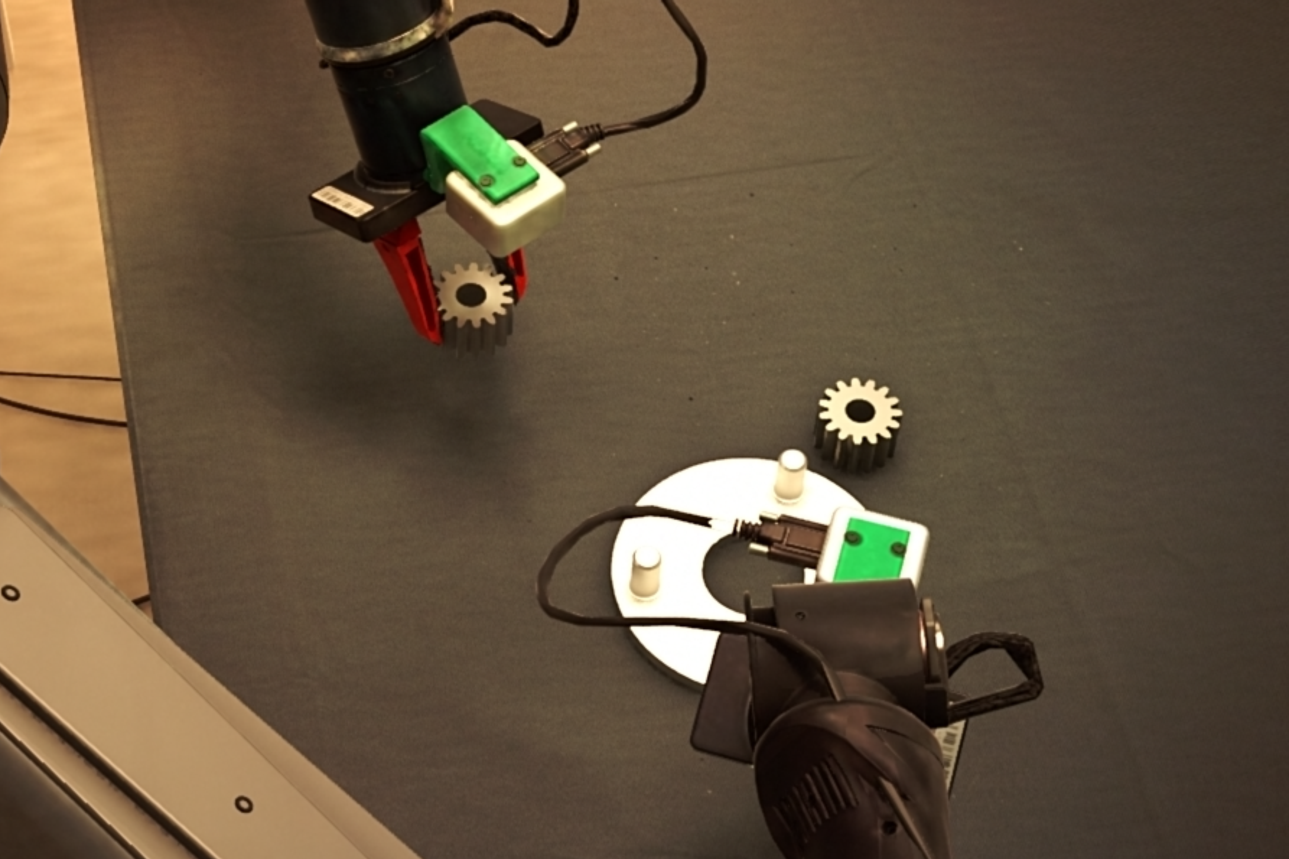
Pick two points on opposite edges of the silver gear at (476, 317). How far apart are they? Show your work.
Actual size ≈ 4.3 cm
Edges: (470, 265), (481, 350)
Size in pixels = √((481 − 470)² + (350 − 265)²) = 86 px
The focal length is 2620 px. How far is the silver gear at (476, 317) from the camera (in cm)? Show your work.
Distance from the camera = focal length × actual size / size in pixels = 2620 × 4.3 / 86 = 131.0 cm
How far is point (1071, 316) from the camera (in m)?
1.387
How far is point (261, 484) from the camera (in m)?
1.309
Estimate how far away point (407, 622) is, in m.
1.262
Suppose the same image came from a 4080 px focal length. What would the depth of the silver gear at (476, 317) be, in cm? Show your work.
Distance from the camera = focal length × actual size / size in pixels = 4080 × 4.3 / 86 = 204.0 cm
